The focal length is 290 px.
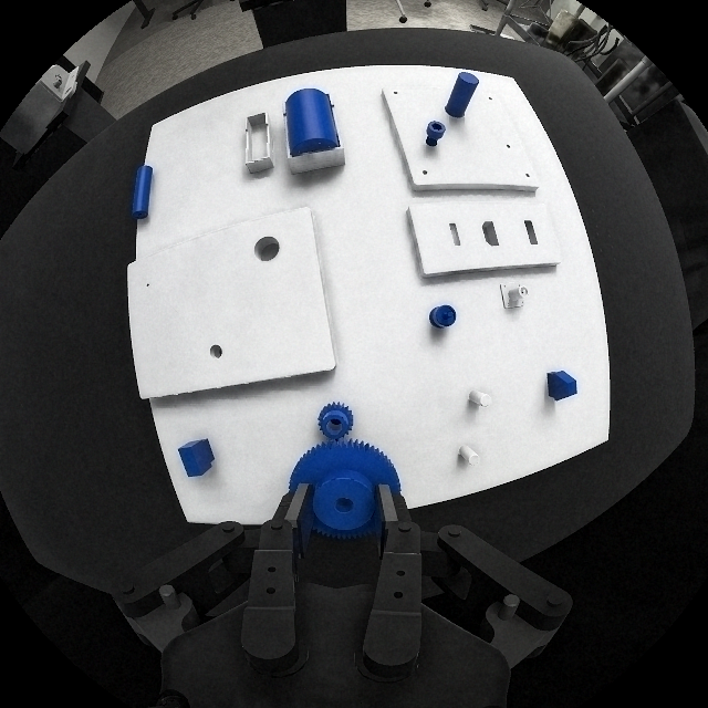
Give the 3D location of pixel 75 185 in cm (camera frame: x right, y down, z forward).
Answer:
(-33.3, -20.2, 18.4)

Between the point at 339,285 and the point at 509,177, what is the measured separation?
0.16m

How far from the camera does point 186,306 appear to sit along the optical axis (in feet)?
0.55

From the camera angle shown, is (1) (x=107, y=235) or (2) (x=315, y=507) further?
(1) (x=107, y=235)

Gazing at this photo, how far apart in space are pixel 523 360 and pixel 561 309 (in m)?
0.06

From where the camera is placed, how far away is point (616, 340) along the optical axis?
0.19 metres

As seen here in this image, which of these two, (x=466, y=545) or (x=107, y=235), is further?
(x=107, y=235)

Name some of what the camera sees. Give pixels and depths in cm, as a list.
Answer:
- thin blue cylinder [139, 197]: 16.6 cm
- blue peg [462, 96]: 14.3 cm
- large blue cylinder [309, 135]: 14.5 cm

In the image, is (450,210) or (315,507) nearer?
(315,507)

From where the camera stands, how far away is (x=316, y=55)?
0.588ft

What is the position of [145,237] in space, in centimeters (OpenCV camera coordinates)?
(-17.2, -9.6, 18.0)

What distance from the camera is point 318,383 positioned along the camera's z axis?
18.4cm

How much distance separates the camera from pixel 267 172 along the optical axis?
17.9 centimetres

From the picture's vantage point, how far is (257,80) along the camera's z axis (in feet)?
0.59

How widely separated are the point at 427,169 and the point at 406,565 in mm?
221

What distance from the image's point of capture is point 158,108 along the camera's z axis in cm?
18.1

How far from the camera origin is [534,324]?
0.18 m

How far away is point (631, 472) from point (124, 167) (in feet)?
2.07
